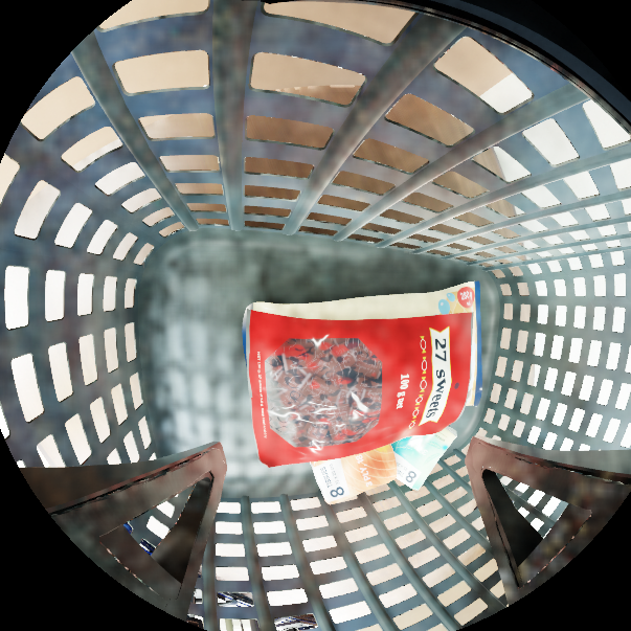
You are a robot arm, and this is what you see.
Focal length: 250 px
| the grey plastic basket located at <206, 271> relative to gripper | left by 0.10 m / up by 0.07 m / forward by 0.09 m |
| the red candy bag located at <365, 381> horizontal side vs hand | right |
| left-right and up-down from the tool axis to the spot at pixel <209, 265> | left by 0.09 m / up by 0.08 m |
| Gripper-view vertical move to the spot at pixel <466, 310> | up |
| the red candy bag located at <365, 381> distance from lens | 0.15 m |
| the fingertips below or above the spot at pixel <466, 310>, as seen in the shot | below |
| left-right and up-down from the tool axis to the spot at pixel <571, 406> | right by 0.24 m / down by 0.05 m |
